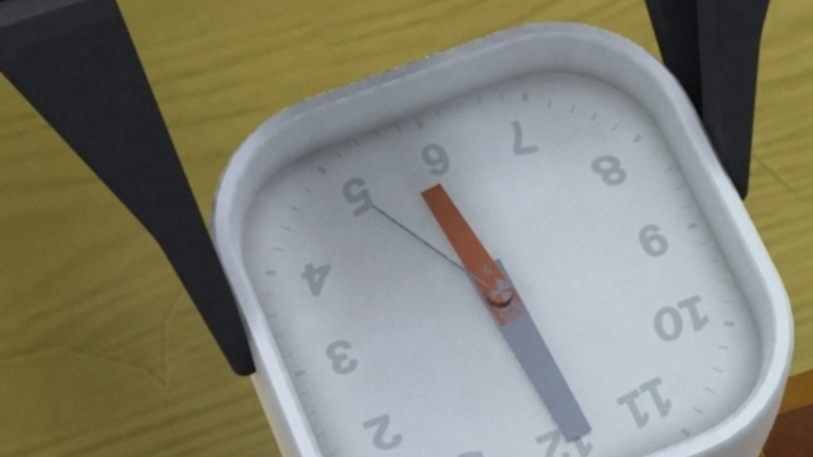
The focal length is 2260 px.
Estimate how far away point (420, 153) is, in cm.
40.1
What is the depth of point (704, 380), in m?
0.386
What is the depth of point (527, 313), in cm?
38.8
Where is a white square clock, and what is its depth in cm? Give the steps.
Location: (517, 337)
Opposite edges: (261, 403), (745, 209)
Apparent size = sqrt((745 - 261)**2 + (403 - 209)**2) = 521 px
Real size ~ 8.8 cm
Distance = focal length * real size / apparent size = 2260 * 8.8 / 521 = 38.2 cm
